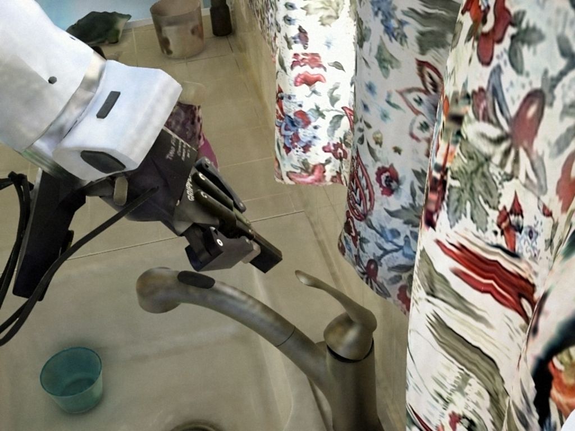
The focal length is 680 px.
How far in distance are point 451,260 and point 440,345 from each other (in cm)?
4.7

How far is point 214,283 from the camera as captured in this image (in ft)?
2.337

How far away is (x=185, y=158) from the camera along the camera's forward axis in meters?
0.495

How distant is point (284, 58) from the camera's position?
57.7cm

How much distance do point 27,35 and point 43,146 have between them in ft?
0.227

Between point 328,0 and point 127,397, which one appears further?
point 127,397

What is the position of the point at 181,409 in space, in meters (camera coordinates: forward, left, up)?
(1.082, 0.169, -0.308)

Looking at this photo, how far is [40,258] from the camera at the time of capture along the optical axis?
0.451 metres

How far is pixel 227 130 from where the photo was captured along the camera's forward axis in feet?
4.376

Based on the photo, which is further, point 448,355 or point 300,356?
point 300,356

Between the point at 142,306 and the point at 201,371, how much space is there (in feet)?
1.381

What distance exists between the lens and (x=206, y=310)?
115.2 cm

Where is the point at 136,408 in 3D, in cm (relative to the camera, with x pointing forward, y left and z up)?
(108.5, 24.0, -30.6)

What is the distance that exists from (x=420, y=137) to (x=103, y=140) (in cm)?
19.8

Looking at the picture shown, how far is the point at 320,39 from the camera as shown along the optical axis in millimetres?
559

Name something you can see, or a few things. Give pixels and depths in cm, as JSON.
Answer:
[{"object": "beige tub", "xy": [185, 27], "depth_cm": 154.6}, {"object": "dark jar", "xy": [218, 7], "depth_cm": 162.8}, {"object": "dark green cloth", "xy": [99, 31], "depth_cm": 169.4}, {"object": "faucet", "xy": [163, 296], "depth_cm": 72.6}, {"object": "teal cup", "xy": [75, 389], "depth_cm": 111.5}]

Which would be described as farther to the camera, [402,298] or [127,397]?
[127,397]

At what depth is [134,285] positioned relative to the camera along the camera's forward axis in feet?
3.569
